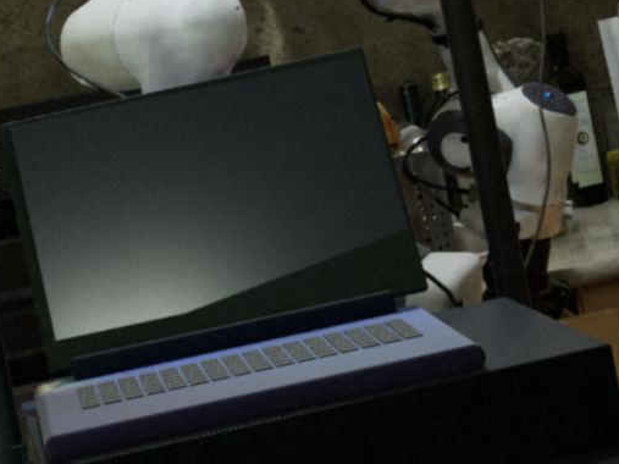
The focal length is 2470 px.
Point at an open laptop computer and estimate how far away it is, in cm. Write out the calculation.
Position in the image: (232, 290)
Opposite edges: (33, 292), (407, 210)
Apparent size = √((407 - 33)² + (292 - 210)²) = 383 px
Actual size ≈ 35.9 cm
Distance from the camera = focal length × actual size / apparent size = 2470 × 35.9 / 383 = 231.5 cm
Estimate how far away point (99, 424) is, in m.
2.031
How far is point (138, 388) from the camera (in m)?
2.158
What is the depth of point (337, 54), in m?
2.382
